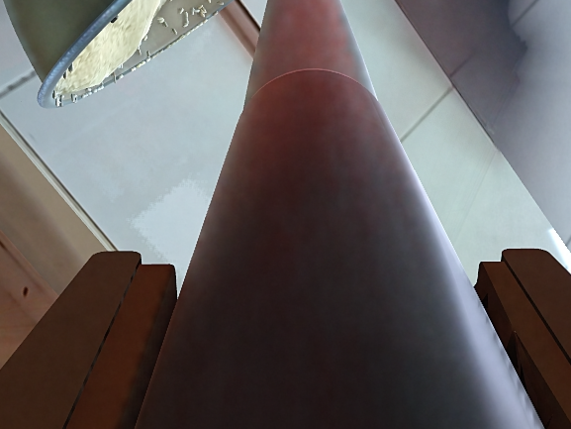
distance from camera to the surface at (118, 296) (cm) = 5.8
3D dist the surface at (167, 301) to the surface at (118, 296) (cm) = 0.5
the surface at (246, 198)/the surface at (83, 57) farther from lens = surface at (83, 57)
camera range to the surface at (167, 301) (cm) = 6.1
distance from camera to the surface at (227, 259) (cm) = 5.6
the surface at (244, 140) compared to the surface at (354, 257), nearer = surface at (354, 257)
